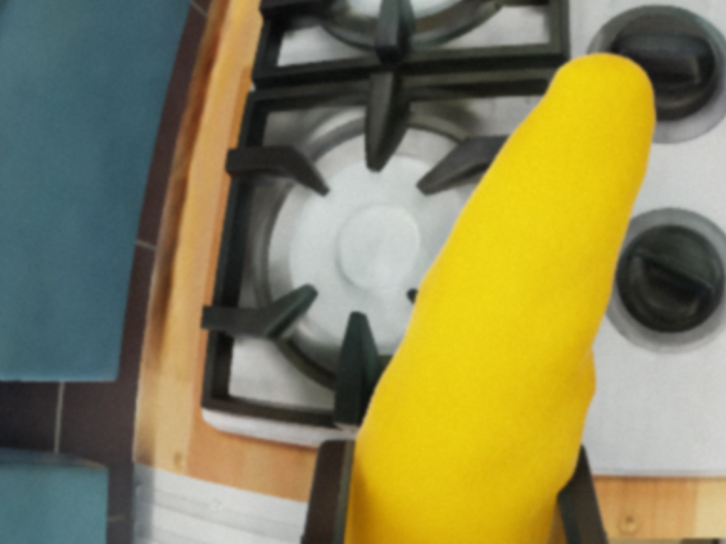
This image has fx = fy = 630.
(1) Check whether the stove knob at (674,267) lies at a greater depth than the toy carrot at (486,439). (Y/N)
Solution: Y
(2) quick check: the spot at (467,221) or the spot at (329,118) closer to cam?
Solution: The spot at (467,221)
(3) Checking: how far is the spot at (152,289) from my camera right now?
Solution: Roughly 29.3 centimetres
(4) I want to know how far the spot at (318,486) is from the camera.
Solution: Roughly 10.2 centimetres
